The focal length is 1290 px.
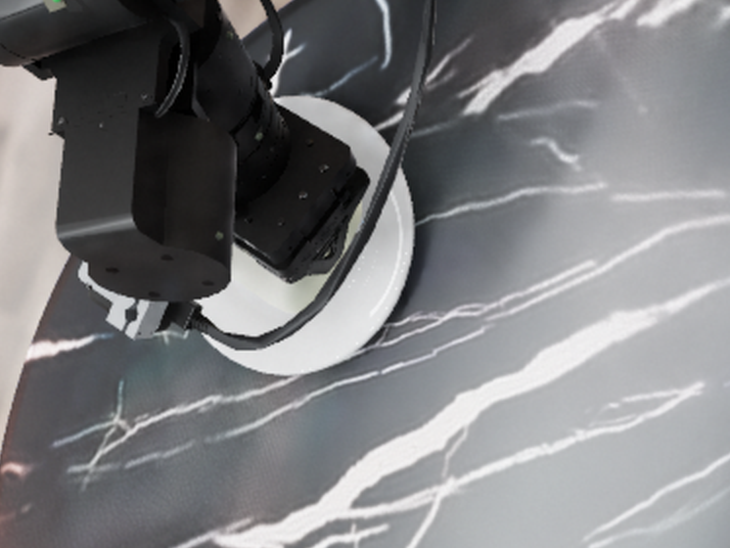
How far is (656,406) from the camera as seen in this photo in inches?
24.93

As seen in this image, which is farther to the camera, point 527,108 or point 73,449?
point 73,449

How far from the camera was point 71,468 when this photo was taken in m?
0.790

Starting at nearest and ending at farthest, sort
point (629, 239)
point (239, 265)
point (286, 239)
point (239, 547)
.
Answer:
point (286, 239) < point (629, 239) < point (239, 265) < point (239, 547)

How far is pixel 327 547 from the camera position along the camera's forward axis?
0.709 m

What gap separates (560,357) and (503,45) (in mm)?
165

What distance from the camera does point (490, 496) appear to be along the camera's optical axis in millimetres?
669

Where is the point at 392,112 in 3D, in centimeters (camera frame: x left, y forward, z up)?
(-1.5, 70.5, 8.8)

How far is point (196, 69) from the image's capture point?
1.674ft

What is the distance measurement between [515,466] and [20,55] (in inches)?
12.94

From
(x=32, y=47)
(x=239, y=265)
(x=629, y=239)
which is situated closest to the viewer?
(x=32, y=47)

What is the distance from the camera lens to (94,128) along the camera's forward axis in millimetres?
489

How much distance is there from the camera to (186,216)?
0.488 m

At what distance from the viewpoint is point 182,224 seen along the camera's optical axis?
486 millimetres

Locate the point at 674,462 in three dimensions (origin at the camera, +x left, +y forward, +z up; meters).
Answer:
(-0.150, 0.628, -0.092)

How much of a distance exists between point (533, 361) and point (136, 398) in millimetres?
251

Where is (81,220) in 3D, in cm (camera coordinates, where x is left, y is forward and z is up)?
(10.6, 47.6, 2.0)

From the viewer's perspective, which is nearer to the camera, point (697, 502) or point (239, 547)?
point (697, 502)

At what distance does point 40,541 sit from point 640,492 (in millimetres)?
381

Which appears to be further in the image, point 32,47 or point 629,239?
point 629,239

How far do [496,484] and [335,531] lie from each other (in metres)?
0.099

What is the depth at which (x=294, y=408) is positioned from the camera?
0.722 meters

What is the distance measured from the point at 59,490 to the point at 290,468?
16.6 centimetres
